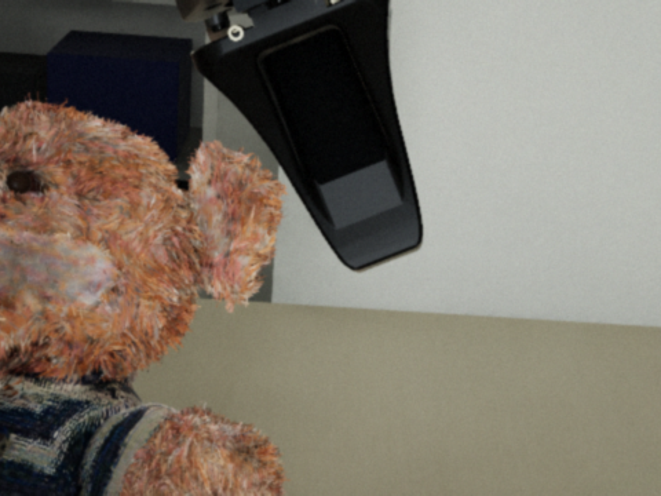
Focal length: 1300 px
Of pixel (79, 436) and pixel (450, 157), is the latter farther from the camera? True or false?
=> True.
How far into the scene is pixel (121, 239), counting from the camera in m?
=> 0.393 m.
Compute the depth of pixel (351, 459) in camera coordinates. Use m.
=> 0.603 m.
